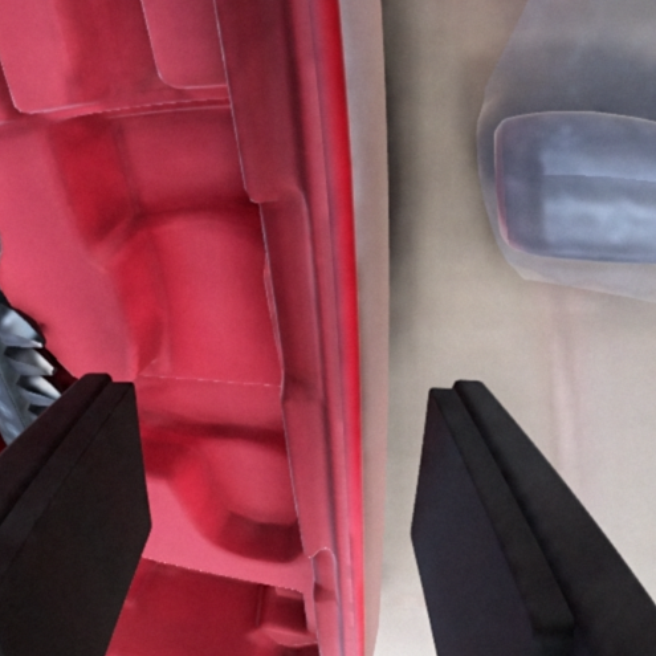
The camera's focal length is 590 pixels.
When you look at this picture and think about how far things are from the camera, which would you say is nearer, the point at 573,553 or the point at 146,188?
point at 573,553
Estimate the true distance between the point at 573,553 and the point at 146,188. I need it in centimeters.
7.3
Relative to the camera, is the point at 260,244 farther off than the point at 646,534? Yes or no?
no
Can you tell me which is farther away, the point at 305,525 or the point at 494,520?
point at 305,525
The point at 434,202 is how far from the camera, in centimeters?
8.8
